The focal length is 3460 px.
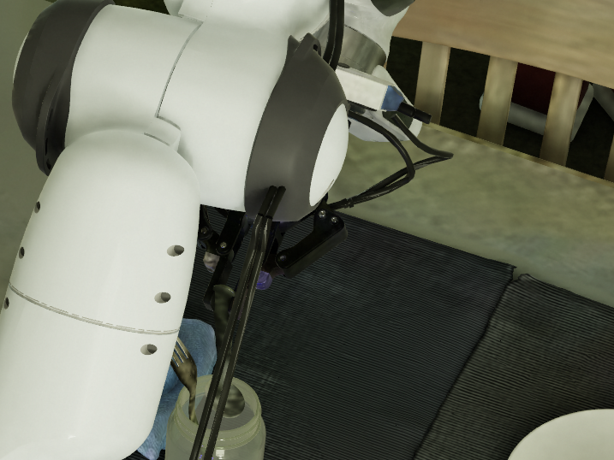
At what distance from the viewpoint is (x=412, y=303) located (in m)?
2.94

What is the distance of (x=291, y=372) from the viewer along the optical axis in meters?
2.87

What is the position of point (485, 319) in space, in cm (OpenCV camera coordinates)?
(15.1, 7.6, 293.9)

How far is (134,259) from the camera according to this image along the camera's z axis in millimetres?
2096

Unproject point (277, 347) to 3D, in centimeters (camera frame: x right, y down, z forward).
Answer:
(-2.5, 9.9, 289.3)

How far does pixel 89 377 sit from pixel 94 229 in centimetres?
9.1

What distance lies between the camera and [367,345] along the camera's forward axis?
290.3 cm

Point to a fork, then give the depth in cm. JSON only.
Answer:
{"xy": [188, 378], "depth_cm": 266.1}

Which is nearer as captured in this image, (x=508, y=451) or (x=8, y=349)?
(x=8, y=349)

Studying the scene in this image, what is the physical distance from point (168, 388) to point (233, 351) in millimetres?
665

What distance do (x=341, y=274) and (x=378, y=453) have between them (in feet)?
0.69

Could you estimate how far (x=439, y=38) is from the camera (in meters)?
3.15

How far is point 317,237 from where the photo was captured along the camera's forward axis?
2567 mm

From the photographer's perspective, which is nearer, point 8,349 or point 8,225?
point 8,349

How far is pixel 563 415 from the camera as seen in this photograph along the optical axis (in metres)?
2.86

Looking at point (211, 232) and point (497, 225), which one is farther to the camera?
point (497, 225)

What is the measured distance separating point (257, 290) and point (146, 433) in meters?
0.80

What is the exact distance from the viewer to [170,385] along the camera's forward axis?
282.9 cm
